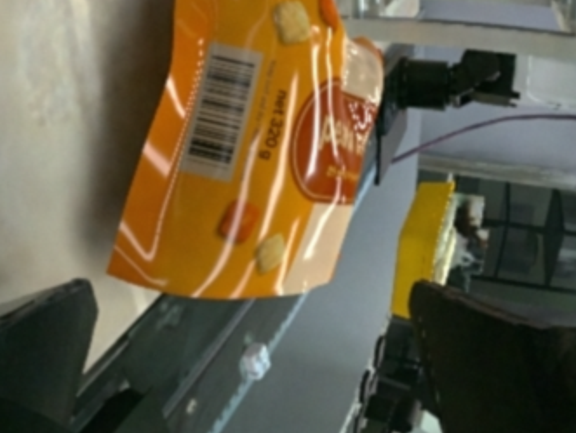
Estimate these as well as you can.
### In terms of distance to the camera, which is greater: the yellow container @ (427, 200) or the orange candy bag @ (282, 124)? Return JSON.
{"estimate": "yellow container"}

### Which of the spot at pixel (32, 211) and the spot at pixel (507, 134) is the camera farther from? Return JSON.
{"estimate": "spot at pixel (507, 134)"}

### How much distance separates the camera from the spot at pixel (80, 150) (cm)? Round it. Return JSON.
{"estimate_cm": 16}

